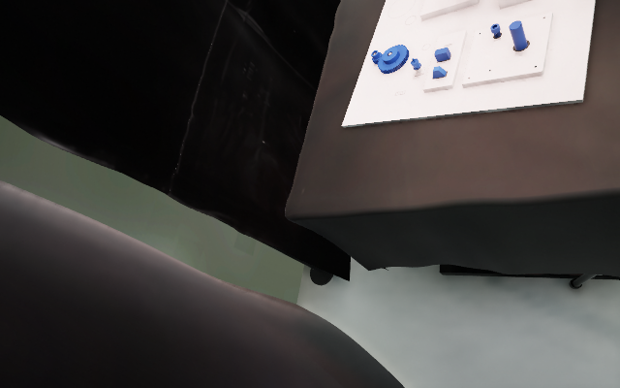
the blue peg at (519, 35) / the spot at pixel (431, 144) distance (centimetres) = 18.9
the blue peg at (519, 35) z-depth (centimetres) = 51.6
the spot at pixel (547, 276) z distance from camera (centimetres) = 103.6
